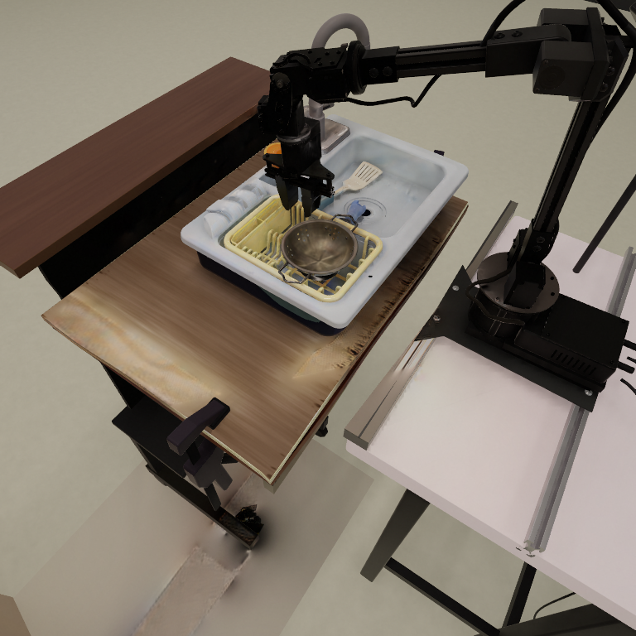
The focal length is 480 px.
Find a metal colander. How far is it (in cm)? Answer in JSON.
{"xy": [320, 262], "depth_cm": 64.8}
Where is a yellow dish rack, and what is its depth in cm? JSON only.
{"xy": [268, 220], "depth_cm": 66.7}
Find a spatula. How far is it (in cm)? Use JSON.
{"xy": [362, 177], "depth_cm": 82.2}
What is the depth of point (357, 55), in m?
0.454
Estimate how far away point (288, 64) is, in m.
0.480
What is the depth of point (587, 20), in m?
0.413
